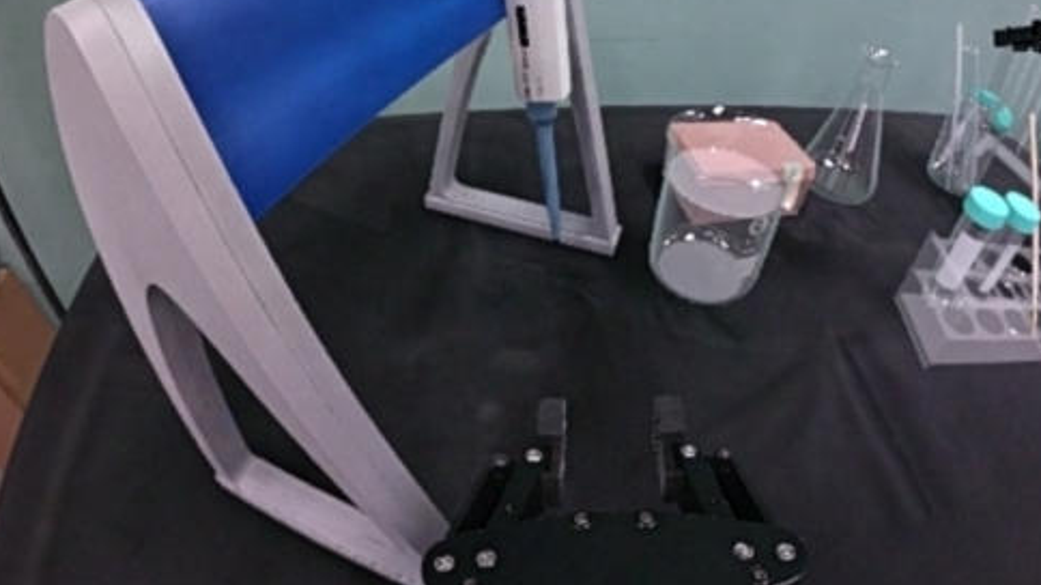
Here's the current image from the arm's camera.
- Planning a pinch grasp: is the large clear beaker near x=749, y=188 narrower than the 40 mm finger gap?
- no
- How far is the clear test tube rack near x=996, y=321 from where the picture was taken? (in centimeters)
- approx. 39.1 cm
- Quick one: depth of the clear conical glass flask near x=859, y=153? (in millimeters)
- approx. 482 mm
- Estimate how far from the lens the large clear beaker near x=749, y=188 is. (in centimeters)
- approx. 32.9 cm
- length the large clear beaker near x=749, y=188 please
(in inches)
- approx. 5.5 in
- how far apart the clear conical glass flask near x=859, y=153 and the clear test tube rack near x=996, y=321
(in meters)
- approx. 0.201 m
